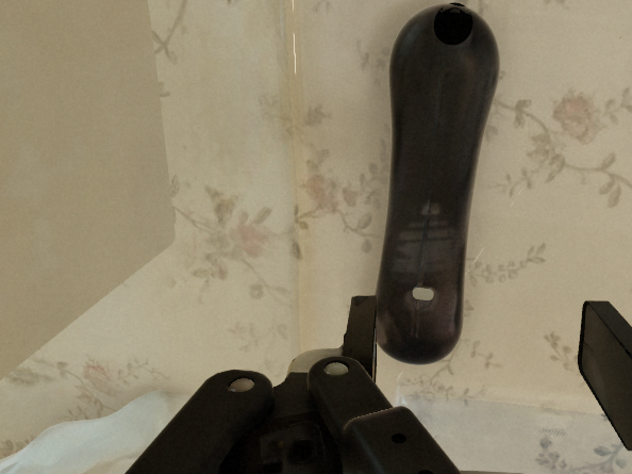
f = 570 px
required lateral move for the spot at (x=485, y=46): Right.
the spot at (x=446, y=75) offset from the jaw tips along pointing direction: 11 centimeters.
Image up/down needed from the gripper axis for the spot at (x=437, y=96): Up.
Up or down in image to aim the fingers at the spot at (x=446, y=75): Up.
